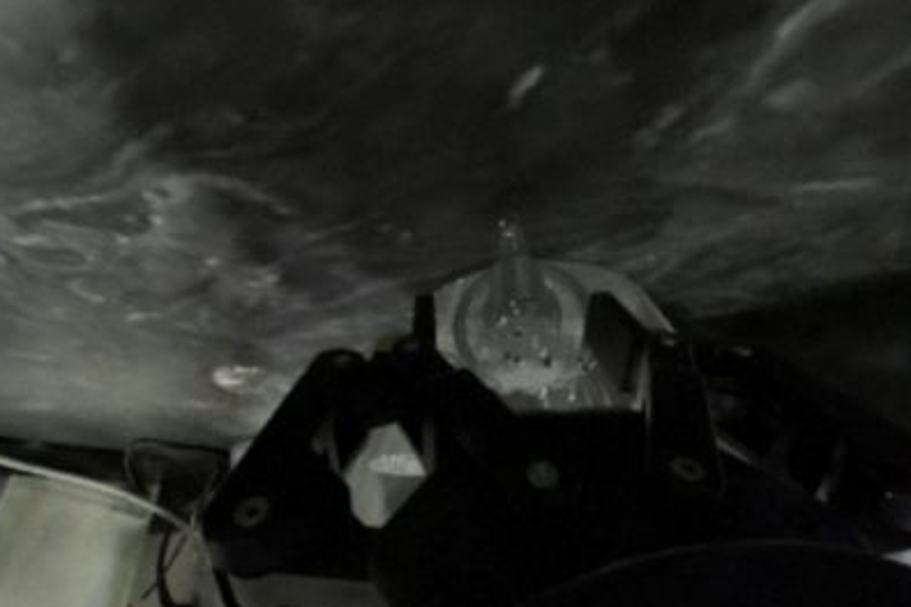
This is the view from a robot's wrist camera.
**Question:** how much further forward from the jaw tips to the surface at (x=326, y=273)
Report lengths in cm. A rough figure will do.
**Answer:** 8 cm

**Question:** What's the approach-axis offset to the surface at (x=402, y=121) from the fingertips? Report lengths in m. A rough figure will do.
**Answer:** 0.02 m

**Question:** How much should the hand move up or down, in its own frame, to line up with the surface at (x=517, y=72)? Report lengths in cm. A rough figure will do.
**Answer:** 8 cm up

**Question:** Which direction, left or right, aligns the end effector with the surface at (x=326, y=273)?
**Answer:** left

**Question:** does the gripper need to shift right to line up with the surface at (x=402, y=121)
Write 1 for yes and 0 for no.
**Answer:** 0

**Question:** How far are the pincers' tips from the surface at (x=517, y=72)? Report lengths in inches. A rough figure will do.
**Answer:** 3 in

